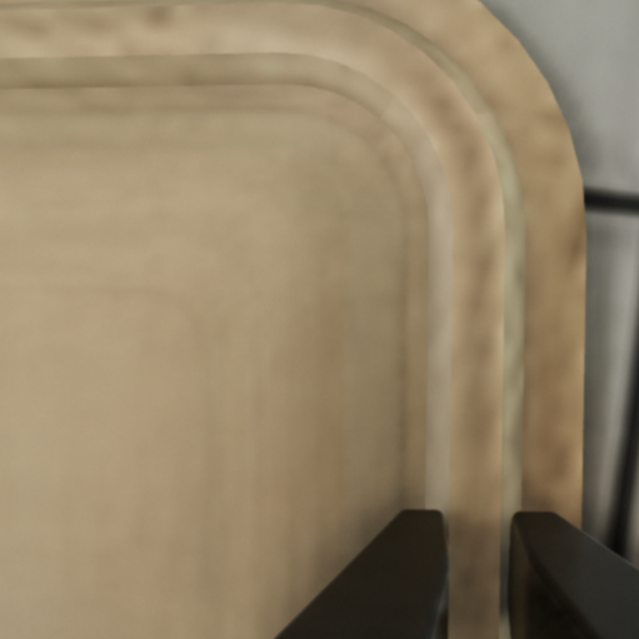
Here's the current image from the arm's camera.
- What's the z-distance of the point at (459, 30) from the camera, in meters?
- Approximately 0.113m.
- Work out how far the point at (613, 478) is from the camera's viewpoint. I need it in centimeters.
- Approximately 11.3cm.
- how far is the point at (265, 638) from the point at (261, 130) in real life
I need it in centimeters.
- Approximately 5.0cm.
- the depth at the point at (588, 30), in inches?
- Approximately 4.5in.
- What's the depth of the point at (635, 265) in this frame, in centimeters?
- Approximately 11.3cm.
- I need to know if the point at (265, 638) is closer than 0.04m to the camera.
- No.
